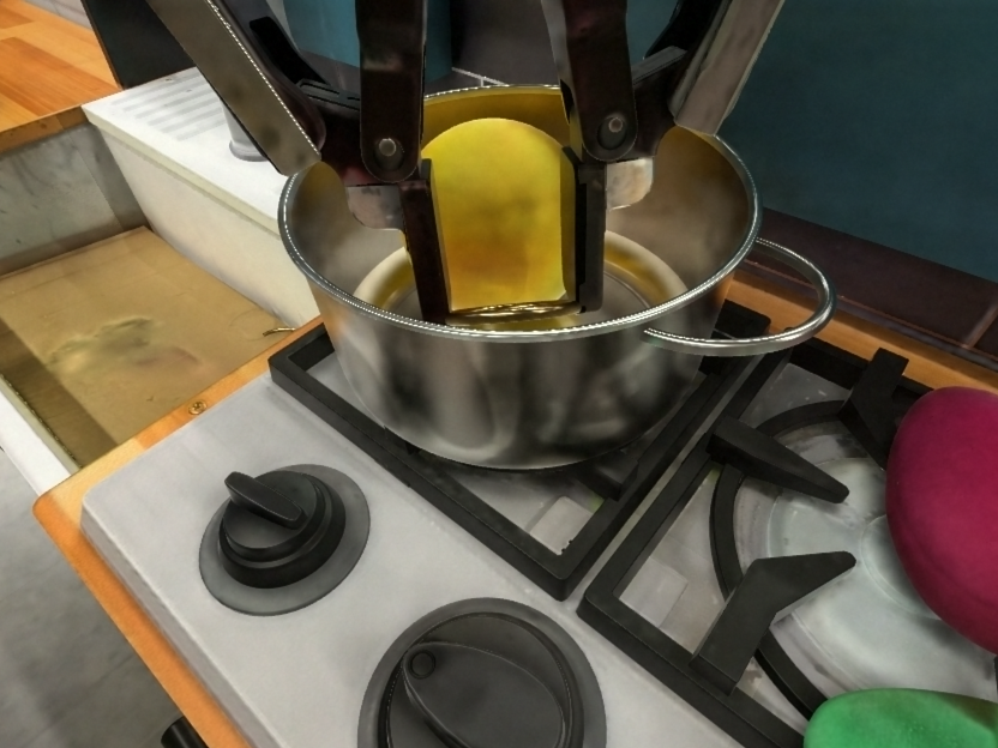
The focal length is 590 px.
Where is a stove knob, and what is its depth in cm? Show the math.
Pixel: (284, 543)
Opposite edges: (219, 529), (345, 529)
Apparent size = 345 - 219 = 126 px
Actual size ~ 3.5 cm
Distance = focal length * actual size / apparent size = 590 * 3.5 / 126 = 16.4 cm
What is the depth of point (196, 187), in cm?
38.8
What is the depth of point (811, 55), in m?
0.186
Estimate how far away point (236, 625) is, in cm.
16.2
